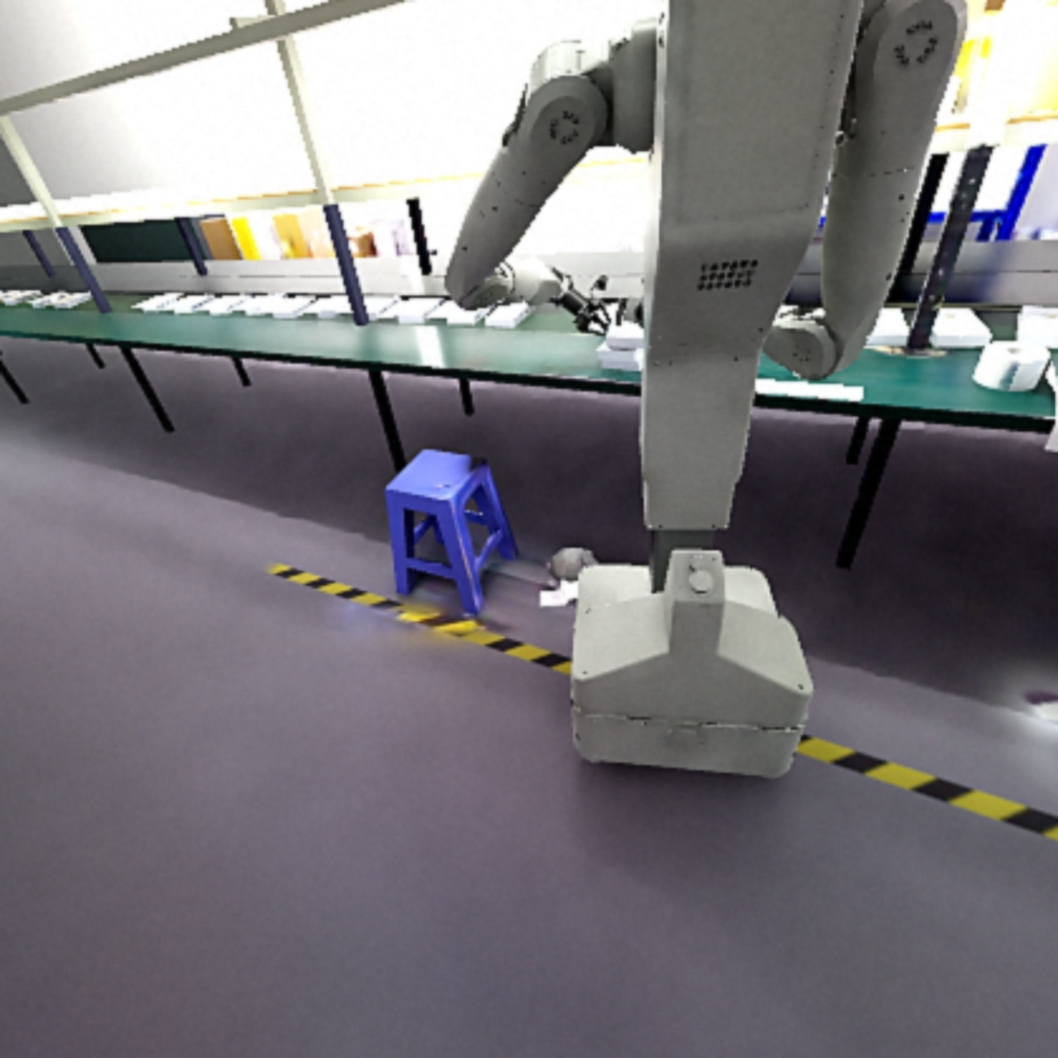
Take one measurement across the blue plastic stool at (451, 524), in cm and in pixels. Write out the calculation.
Actual span ≈ 49.2 cm
Edges: (443, 452), (461, 598)
Apparent span = √((461 − 443)² + (598 − 452)²) = 147 px
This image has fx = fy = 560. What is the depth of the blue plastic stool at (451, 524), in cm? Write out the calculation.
Depth = focal length × actual span ÷ apparent span = 560 × 49.2 ÷ 147 = 187.4 cm
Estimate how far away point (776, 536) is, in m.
1.99
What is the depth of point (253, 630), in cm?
200.0
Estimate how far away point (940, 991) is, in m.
1.02
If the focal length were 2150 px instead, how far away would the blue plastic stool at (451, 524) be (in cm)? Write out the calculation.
Depth = focal length × actual span ÷ apparent span = 2150 × 49.2 ÷ 147 = 719.6 cm
